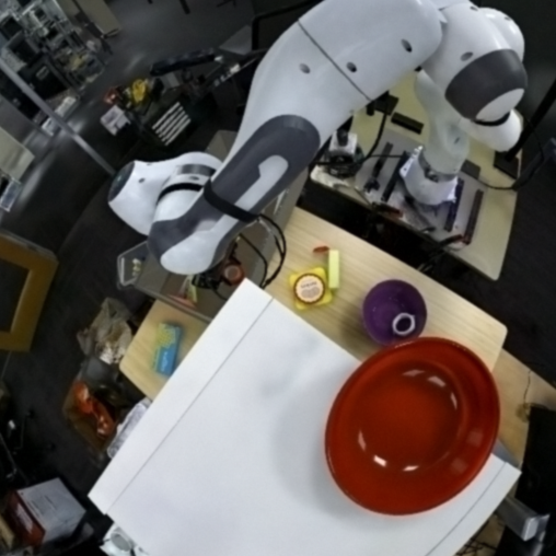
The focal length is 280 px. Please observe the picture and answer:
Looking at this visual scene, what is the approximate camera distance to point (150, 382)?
0.70m

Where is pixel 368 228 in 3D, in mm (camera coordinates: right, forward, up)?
(305, 913, 168)

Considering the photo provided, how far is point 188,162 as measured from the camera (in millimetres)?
344

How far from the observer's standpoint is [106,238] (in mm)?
1925

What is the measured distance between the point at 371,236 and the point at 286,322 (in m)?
1.34

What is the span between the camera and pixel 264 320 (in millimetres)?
282

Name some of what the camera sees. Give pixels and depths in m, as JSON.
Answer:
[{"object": "purple bowl", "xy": [400, 298], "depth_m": 0.650}, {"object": "turkey lunch meat package", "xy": [316, 280], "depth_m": 0.692}, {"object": "red bowl", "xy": [417, 400], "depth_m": 0.235}]

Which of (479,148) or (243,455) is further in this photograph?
(479,148)

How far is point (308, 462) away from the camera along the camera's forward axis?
0.777 feet

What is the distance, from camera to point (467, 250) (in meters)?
0.73

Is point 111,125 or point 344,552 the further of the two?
point 111,125

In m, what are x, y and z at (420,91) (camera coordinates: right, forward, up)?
(0.297, 0.446, 0.388)

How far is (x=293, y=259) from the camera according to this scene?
73.2 cm

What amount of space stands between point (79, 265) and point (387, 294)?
7.448 ft

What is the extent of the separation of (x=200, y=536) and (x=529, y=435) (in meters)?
0.82

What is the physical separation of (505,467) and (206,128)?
251.1 centimetres

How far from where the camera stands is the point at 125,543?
16.07 inches

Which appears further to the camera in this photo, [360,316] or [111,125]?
[111,125]
